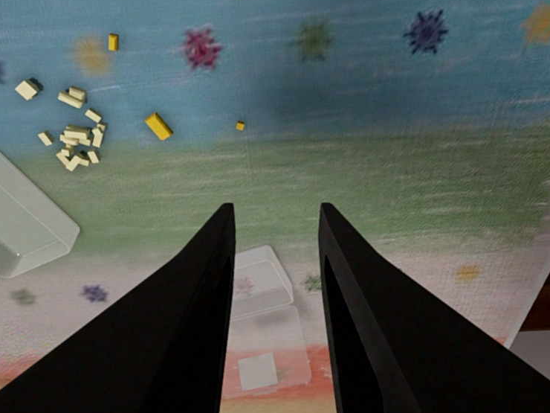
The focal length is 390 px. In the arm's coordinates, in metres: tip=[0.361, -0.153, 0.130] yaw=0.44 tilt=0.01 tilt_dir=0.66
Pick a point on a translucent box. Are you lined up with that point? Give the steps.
Translucent box: pixel (9, 228)
Going straight down, the gripper lands at: (272, 67)
Gap right in the picture ≈ -0.189 m
Gap up in the picture ≈ -0.117 m
Picture right, in the arm's axes = (cos(yaw), sin(yaw)) = (cos(0.44), sin(0.44)) = (0.905, 0.426)
Picture up, in the arm's axes = (-sin(yaw), cos(yaw)) = (-0.426, 0.905)
Move = gap right * picture right + gap up * picture up = -0.189 * (0.905, 0.426) + (-0.117) * (-0.426, 0.905) = (-0.121, -0.186) m
Goal = tip + move = (0.361, -0.153) + (-0.121, -0.186) = (0.240, -0.339) m
Length of the move = sqrt((-0.121)^2 + (-0.186)^2) = 0.222 m
Lined up (within 0.02 m)? 0.222 >= 0.02, so no
